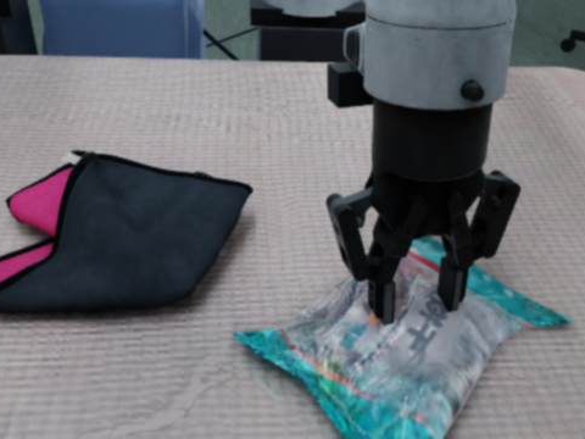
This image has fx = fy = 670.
Of pixel (96, 411) and pixel (4, 95), which is a longer way from the camera?
Answer:
Pixel (4, 95)
How far off is pixel (33, 415) from whoever took this picture?
Answer:
444 mm
Work out which of pixel (289, 400) and pixel (94, 83) is closer to the camera.
Answer:
Pixel (289, 400)
Along the camera's optical axis, how much farther is pixel (201, 67) than pixel (508, 194)?
Answer:
392 mm
Estimate the distance that separates pixel (289, 400) and pixel (4, 95).
Answer:
517 mm
